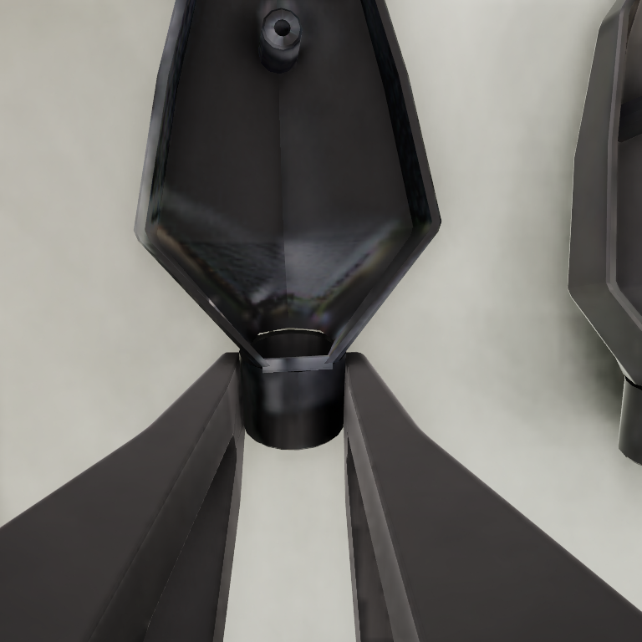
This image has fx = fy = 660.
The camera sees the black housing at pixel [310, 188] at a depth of 4.7 inches.
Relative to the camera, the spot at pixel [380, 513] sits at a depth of 2.6 inches.
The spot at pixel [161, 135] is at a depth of 3.9 inches.
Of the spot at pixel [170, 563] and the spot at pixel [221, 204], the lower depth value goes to the spot at pixel [170, 563].
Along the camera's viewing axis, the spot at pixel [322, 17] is 4.3 inches out.
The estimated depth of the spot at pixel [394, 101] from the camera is 4.2 inches.
